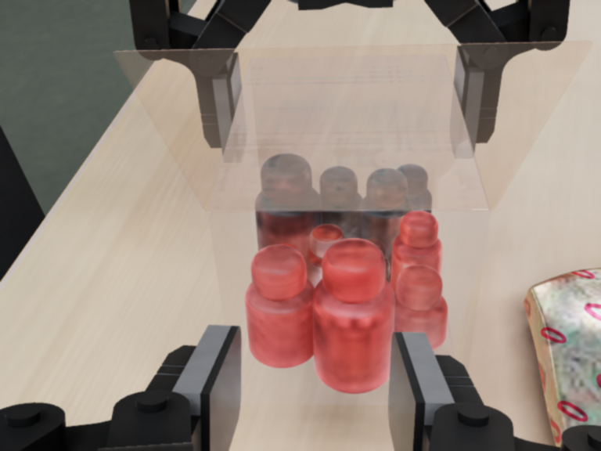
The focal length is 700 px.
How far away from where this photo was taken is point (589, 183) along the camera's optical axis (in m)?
0.430

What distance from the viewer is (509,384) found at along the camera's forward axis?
13.57 inches

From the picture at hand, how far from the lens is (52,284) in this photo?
402mm

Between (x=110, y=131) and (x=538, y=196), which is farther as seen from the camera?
(x=110, y=131)

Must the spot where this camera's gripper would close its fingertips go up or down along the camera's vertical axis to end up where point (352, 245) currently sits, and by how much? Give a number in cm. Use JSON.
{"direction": "up", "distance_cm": 2.7}

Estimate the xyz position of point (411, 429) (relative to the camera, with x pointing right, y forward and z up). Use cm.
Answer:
(1.9, 12.2, -3.5)

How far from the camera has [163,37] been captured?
9.36 inches

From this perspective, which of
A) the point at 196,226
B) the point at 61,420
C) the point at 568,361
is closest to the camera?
the point at 61,420

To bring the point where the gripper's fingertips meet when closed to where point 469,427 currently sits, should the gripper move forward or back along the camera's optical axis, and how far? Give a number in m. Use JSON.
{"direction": "back", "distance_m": 0.043}

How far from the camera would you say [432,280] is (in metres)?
0.249

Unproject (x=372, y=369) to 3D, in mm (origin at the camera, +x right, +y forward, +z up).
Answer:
(25, 240, -49)

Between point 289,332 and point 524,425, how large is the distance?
5.86 inches

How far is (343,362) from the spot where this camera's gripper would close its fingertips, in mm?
89

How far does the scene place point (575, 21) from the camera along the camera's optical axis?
1.783 ft

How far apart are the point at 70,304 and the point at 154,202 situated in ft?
0.277

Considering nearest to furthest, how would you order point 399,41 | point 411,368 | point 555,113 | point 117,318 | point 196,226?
point 411,368
point 117,318
point 196,226
point 555,113
point 399,41

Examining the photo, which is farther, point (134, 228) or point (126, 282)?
point (134, 228)

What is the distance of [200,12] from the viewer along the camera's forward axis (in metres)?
0.582

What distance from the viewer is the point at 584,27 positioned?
1.766 ft

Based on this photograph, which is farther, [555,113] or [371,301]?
[555,113]

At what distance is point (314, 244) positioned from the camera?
271 mm

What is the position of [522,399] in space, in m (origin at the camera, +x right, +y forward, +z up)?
(0.107, 0.339, -0.084)

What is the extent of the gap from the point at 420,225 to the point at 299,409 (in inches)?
4.97

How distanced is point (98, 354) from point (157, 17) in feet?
0.662

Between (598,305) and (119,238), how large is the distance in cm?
26.7

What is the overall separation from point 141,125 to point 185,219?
9.9cm

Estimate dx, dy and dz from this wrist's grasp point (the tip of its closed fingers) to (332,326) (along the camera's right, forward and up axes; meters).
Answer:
(0.008, 0.079, 0.000)
